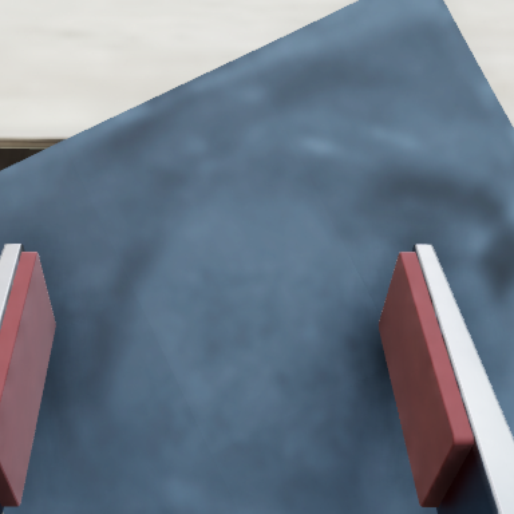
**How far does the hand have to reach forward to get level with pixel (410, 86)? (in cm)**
4.3

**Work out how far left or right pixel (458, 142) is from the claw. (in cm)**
5.5 to the right

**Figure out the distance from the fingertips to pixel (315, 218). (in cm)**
3.0

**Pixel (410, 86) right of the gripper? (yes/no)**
Yes.

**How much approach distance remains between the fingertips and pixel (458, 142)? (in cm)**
3.3

